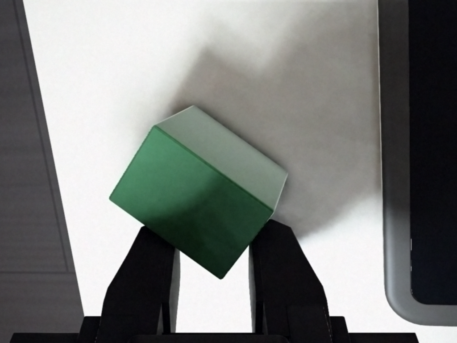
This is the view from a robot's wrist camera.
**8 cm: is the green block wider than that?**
No.

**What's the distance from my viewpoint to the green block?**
Approx. 12.7 cm.

